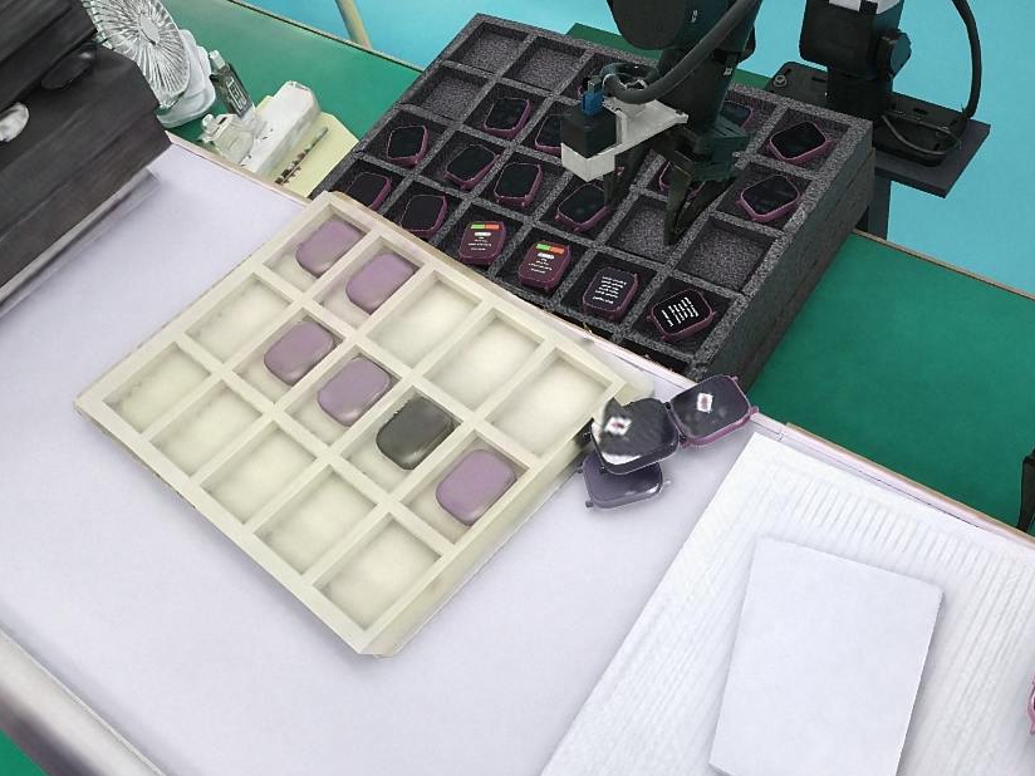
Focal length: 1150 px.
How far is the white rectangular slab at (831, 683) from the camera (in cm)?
56.0
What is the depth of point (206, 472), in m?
0.73
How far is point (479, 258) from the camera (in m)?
1.01
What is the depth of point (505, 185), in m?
1.05
